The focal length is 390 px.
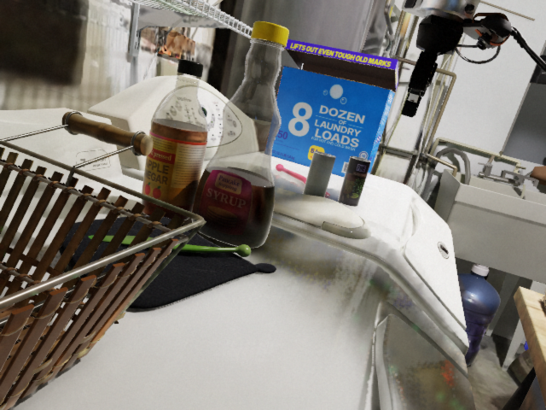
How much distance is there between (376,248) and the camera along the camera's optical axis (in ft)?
1.821

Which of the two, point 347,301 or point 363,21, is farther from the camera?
point 363,21

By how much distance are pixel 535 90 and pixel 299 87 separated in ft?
5.599

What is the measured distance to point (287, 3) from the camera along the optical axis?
1.278 metres

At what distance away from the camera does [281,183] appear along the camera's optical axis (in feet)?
2.633

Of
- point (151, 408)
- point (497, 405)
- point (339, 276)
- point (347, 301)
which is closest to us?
point (151, 408)

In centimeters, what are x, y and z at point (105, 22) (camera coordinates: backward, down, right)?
(-97.3, -45.7, -42.0)

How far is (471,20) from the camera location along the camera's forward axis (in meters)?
0.632

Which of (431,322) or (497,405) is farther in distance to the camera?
(497,405)

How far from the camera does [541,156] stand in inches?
83.02

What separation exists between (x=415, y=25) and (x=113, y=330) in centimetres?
232.3

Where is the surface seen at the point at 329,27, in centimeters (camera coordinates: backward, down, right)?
(-130.4, -59.5, 19.1)

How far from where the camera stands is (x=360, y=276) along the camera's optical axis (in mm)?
461

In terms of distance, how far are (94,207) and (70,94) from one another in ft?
2.600

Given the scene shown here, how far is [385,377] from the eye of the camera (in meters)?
0.324

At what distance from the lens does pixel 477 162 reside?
7.189 feet

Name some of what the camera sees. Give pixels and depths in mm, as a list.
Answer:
- detergent dispenser lid (319, 207): 637 mm
- pepper shaker (345, 195): 751 mm
- salt shaker (320, 162): 689 mm
- basket (102, 313): 220 mm
- syrup bottle (239, 180): 434 mm
- green utensil (241, 249): 414 mm

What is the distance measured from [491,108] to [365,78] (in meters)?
1.384
